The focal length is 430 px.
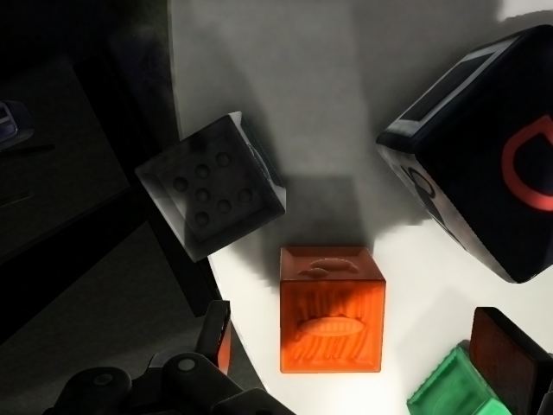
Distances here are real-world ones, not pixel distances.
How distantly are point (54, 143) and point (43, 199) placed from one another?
139 millimetres

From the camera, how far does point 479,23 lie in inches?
9.37

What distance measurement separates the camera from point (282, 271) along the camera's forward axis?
0.230 m

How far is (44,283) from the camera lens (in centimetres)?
45.1

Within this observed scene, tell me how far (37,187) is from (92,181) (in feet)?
0.437

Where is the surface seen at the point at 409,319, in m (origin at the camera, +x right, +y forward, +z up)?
(0.086, 0.281, -0.073)

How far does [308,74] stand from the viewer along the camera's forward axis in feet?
0.808

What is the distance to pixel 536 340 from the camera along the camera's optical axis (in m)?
0.283

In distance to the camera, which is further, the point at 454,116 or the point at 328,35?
the point at 328,35

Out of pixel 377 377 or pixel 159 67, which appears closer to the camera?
pixel 377 377

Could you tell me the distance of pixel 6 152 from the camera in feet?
1.083

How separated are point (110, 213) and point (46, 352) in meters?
0.706

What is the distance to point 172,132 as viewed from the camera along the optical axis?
0.986m

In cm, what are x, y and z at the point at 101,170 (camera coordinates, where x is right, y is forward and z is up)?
(-40.8, 101.0, 8.6)

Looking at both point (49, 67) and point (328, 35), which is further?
point (49, 67)

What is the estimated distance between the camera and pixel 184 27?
24.2 cm

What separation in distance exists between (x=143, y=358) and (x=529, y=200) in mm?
1125

